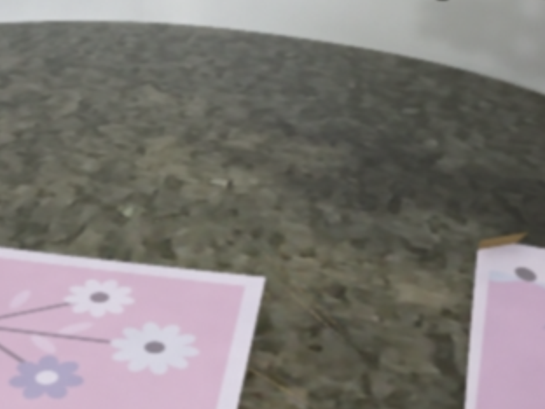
Which is nearest the camera out of the pink flower card seen at (42, 329) and the spot at pixel (374, 137)?
pink flower card seen at (42, 329)
Which is closer: the spot at pixel (27, 341), the spot at pixel (477, 217)?
spot at pixel (27, 341)
For this image, is the camera closer to the spot at pixel (514, 189) or not, when compared with the spot at pixel (119, 305)? True or false?
False
Say the depth of the spot at pixel (200, 226). Report lengths in cm. Digits only.
53.5
depth from camera for the spot at pixel (467, 221)
Report lengths in cm. Digits only.
56.3
I want to know how far the spot at pixel (374, 137) is from the pink flower card seen at (42, 329). Report lengths in cm. Digits only.
29.1
